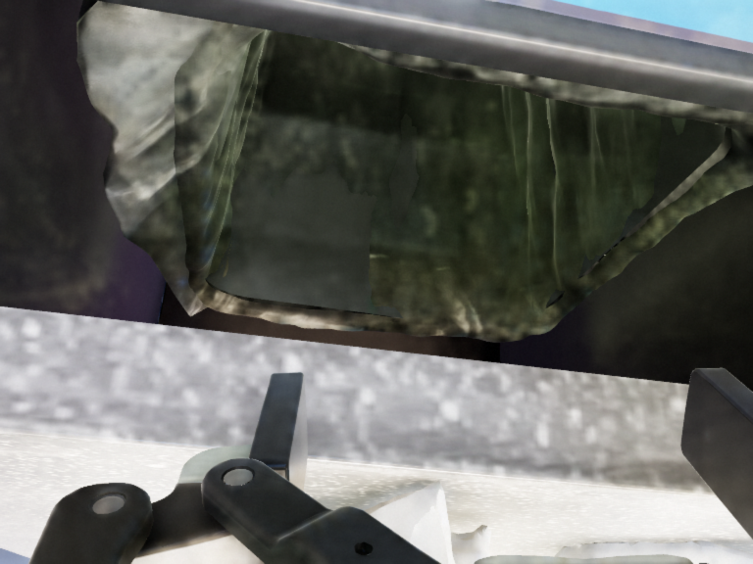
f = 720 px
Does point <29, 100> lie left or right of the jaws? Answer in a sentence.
With the gripper as reference, point <29, 100> sits to the left.
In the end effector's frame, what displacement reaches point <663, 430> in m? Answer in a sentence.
Along the gripper's own axes, point <663, 430> is offset from the fingertips by 0.060 m to the right, 0.032 m down and 0.031 m forward.
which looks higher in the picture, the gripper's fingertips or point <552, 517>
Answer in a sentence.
In the picture, the gripper's fingertips appear higher than point <552, 517>.
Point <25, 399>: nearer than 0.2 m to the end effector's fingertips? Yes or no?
Yes
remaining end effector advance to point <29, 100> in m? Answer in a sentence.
The remaining forward travel before the fingers are even with point <29, 100> is 0.206 m.
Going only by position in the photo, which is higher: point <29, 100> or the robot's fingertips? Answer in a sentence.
Point <29, 100> is higher in the photo.
